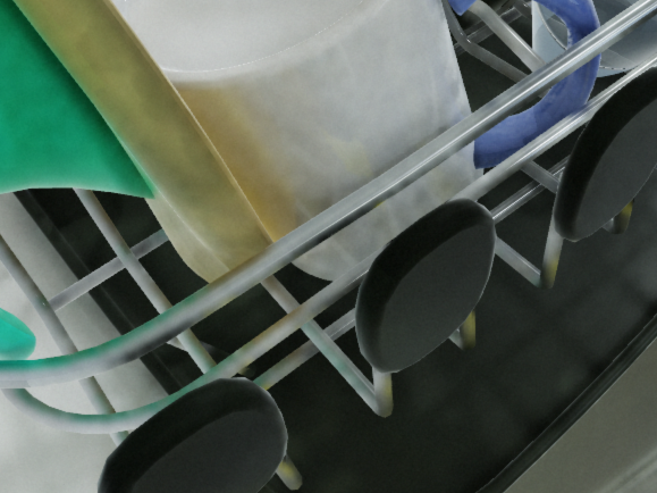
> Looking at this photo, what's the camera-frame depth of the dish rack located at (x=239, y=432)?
The camera is 165 millimeters from the dish rack located at (x=239, y=432).
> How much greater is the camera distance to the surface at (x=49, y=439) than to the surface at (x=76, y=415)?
It's 109 millimeters farther away.
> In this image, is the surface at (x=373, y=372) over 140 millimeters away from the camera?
Yes
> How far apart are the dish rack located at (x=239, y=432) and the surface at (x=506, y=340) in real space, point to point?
Best guess: 158 millimeters.
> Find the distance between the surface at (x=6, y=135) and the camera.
It's 179 millimeters away.
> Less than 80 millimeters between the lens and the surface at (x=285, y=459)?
No
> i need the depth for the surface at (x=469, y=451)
The depth is 279 millimeters.
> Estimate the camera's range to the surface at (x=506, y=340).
That's 301 millimeters.
